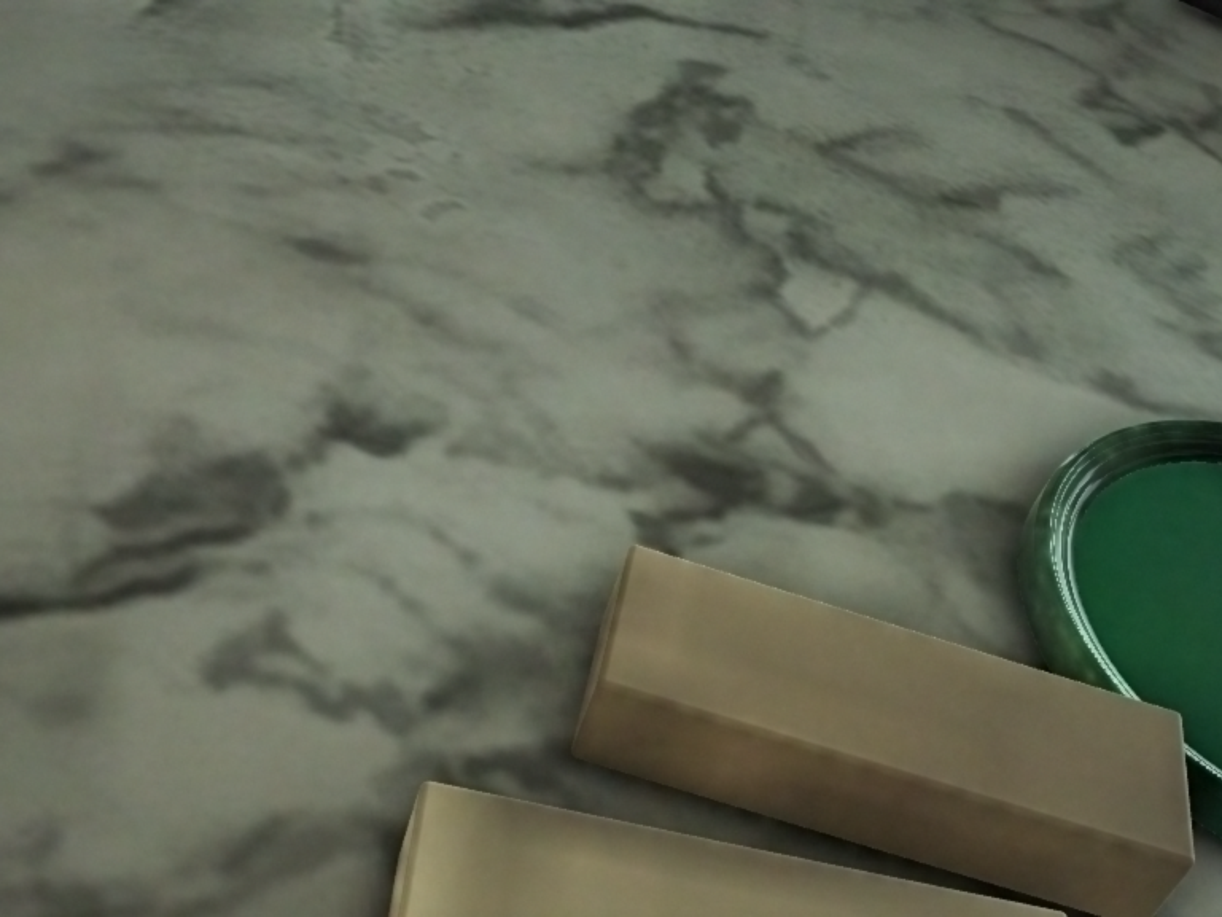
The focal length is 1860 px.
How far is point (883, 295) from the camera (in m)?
0.320
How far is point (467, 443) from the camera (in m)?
0.266
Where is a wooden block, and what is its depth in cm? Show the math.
Pixel: (1055, 764)
Edges: (595, 647), (1191, 831)
Apparent span = sqrt((1191 - 595)**2 + (831 - 647)**2) = 624 px
Real span ~ 7.6 cm
Depth = focal length * real span / apparent span = 1860 * 7.6 / 624 = 22.7 cm
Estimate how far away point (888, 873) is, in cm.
22.9
